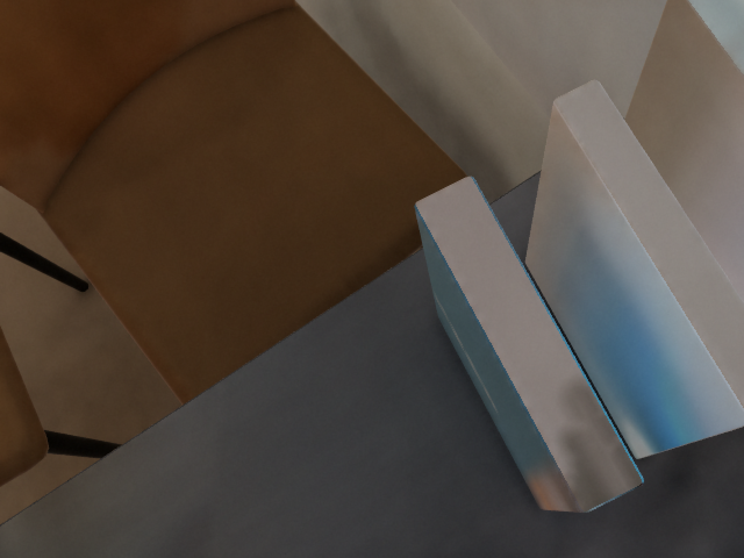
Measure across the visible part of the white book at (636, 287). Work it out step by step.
Physical size: about 14.9 cm
Endpoints: (548, 130), (719, 433)
Size in pixels = sqrt((719 - 548)^2 + (433 - 130)^2) = 348 px
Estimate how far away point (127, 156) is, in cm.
93.9
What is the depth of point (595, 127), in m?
0.335
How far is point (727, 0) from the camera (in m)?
0.344
